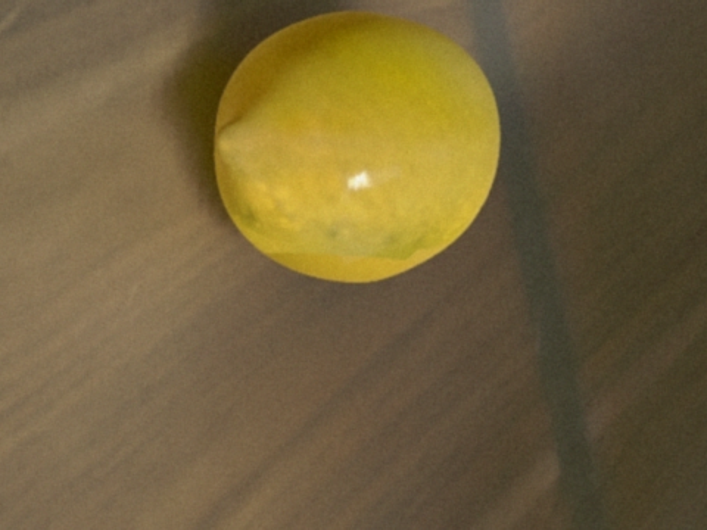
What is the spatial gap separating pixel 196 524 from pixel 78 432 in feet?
0.161

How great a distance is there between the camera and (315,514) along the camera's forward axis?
0.589 meters

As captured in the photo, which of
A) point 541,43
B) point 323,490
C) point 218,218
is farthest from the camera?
point 541,43

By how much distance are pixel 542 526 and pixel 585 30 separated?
0.148m

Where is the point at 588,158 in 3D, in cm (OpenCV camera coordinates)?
(7.0, -3.2, 70.6)

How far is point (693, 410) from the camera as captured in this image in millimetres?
770

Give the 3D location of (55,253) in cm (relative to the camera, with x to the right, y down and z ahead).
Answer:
(-6.4, -0.2, 50.4)

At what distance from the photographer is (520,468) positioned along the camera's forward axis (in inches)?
26.59

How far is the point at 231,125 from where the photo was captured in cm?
51.4

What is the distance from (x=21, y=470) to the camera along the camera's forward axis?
496mm

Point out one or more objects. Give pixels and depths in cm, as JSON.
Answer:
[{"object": "yellow lemon", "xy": [305, 152], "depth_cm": 51.3}]

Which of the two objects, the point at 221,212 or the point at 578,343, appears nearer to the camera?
the point at 221,212

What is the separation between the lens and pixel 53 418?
1.656 ft

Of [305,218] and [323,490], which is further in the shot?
[323,490]

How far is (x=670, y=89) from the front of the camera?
29.61 inches

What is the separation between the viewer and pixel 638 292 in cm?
73.6

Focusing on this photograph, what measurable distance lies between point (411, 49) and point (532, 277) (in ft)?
0.535

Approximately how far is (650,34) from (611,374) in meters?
0.108
